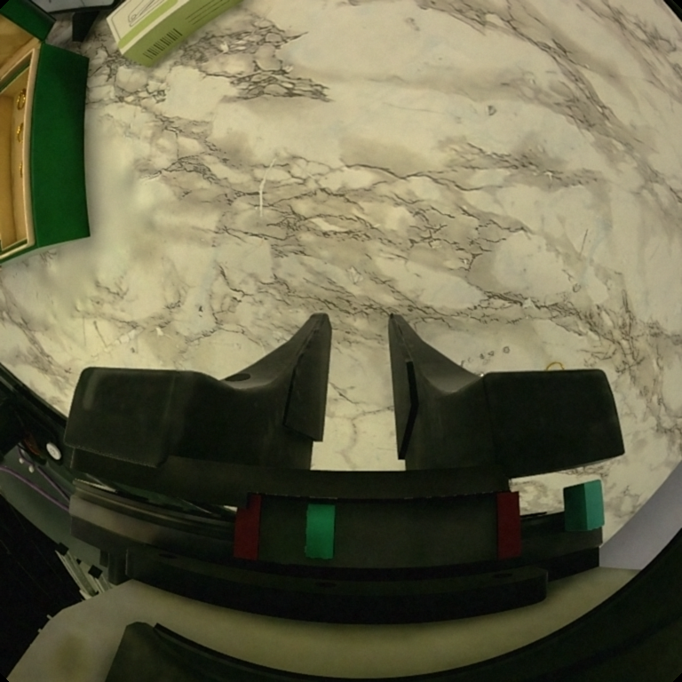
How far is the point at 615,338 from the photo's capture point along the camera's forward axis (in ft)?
0.670

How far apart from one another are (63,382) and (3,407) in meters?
0.167

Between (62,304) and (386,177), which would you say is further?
(62,304)

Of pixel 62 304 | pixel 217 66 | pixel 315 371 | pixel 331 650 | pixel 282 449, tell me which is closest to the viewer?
pixel 331 650

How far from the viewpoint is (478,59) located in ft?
0.475

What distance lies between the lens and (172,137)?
0.180 metres

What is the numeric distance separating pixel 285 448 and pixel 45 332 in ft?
1.133

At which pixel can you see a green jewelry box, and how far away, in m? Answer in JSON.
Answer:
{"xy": [53, 172], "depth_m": 0.155}

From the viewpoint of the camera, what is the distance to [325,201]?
0.192m

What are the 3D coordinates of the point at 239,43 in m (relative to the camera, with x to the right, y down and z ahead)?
(-0.070, -0.204, 0.151)

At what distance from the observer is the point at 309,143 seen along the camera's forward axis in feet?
0.587

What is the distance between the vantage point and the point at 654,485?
26.4 cm

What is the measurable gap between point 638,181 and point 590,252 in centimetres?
8.1

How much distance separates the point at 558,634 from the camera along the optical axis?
0.027 feet

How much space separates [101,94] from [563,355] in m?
0.431

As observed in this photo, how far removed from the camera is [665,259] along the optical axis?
0.570 feet

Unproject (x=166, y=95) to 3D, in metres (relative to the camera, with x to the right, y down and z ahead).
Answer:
(-0.126, -0.178, 0.167)

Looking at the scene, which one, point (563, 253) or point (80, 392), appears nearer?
point (80, 392)
